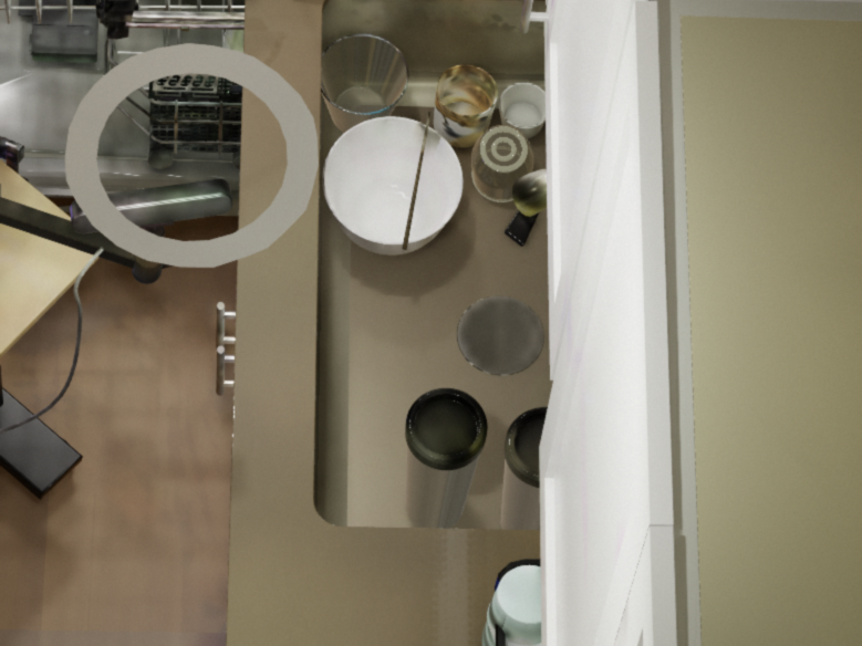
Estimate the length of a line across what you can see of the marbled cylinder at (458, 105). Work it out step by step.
Physical size ~ 7.6 cm
Opposite edges: (434, 103), (494, 108)
Size in the image = sqrt((494 - 434)**2 + (108 - 103)**2) = 60 px
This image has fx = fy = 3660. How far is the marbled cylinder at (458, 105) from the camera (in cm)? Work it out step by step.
Distance = focal length * physical size / size in the image = 3660 * 7.6 / 60 = 463.6 cm
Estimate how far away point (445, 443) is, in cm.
425.0
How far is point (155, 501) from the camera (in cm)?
516.7
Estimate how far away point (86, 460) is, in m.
5.187
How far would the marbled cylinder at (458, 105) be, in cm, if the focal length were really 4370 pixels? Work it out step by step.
Distance = focal length * physical size / size in the image = 4370 * 7.6 / 60 = 553.5 cm
